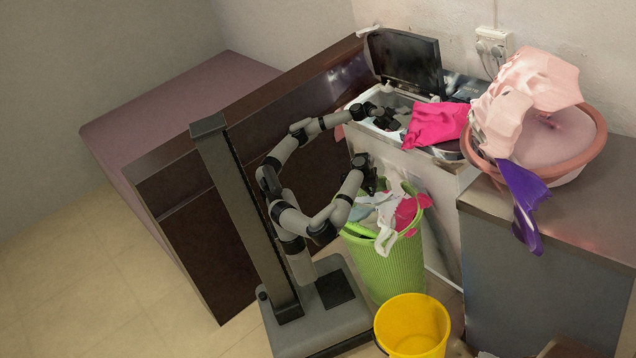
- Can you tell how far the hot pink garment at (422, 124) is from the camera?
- 2.04m.
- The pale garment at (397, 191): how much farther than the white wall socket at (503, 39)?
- Looks like 0.33m.
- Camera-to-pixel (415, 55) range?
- Roughly 2.24m.
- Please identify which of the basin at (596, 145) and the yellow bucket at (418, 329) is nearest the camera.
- The basin, it seems.
